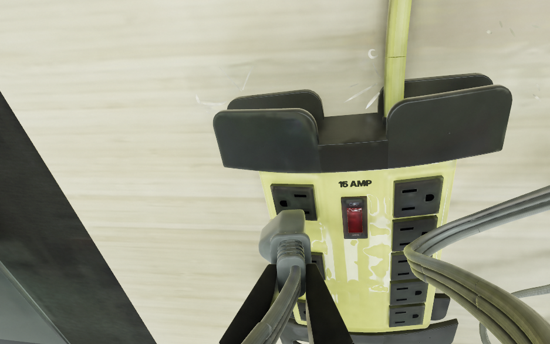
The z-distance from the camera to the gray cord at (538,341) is 3.7 cm.
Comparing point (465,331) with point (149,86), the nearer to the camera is point (149,86).
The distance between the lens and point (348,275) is 20.1 cm.
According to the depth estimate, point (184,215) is 26.3 cm from the camera.
